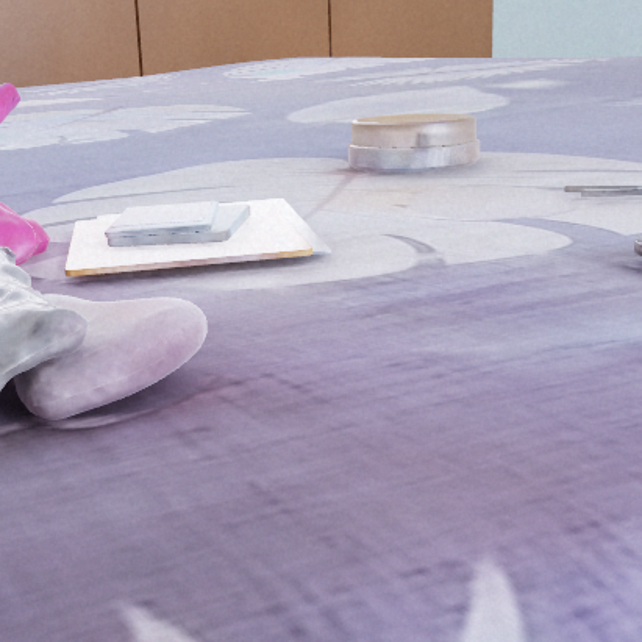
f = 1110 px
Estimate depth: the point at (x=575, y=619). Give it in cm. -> 18.0
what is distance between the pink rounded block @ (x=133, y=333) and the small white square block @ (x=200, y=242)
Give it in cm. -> 17.8
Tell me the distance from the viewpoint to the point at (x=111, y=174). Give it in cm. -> 71.0
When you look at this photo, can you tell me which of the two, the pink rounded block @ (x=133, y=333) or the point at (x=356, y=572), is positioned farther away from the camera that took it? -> pink rounded block @ (x=133, y=333)
